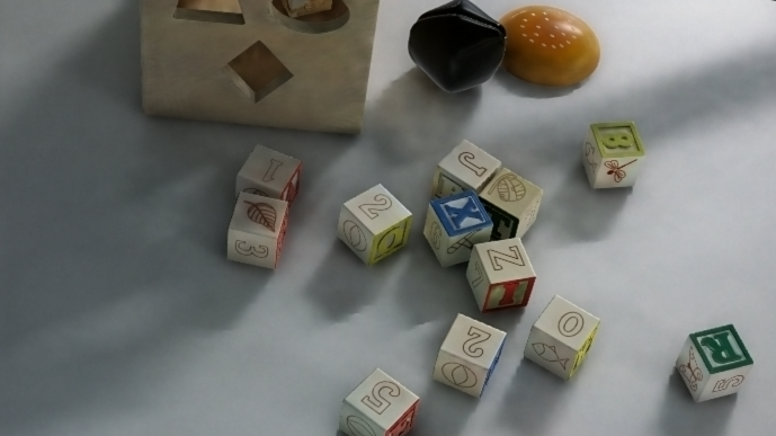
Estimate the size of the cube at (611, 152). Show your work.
True span: about 4.1 cm
Edge pixels: (610, 122), (614, 186)
Span in the image = sqrt((614 - 610)^2 + (186 - 122)^2) = 64 px
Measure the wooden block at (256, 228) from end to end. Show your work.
True span: about 4.0 cm
Edge pixels: (249, 263), (264, 197)
Span in the image = sqrt((264 - 249)^2 + (263 - 197)^2) = 68 px
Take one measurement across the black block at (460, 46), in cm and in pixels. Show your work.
True span: about 6.0 cm
Edge pixels: (425, 12), (492, 76)
Span in the image = sqrt((492 - 425)^2 + (76 - 12)^2) = 93 px
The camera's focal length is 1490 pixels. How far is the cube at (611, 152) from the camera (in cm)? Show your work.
Distance from the camera = focal length * true span / span in the image = 1490 * 4.1 / 64 = 95.5 cm
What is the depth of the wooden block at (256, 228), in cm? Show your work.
Distance from the camera = focal length * true span / span in the image = 1490 * 4.0 / 68 = 87.6 cm
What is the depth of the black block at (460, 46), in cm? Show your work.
Distance from the camera = focal length * true span / span in the image = 1490 * 6.0 / 93 = 96.1 cm
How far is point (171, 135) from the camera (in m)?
0.941
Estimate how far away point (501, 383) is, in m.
0.865
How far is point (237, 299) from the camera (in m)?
0.874
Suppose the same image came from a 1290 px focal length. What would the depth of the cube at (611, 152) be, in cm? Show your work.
Distance from the camera = focal length * true span / span in the image = 1290 * 4.1 / 64 = 82.6 cm
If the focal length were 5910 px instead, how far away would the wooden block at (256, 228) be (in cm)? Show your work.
Distance from the camera = focal length * true span / span in the image = 5910 * 4.0 / 68 = 347.6 cm
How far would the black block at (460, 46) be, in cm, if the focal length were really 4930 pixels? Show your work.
Distance from the camera = focal length * true span / span in the image = 4930 * 6.0 / 93 = 318.1 cm
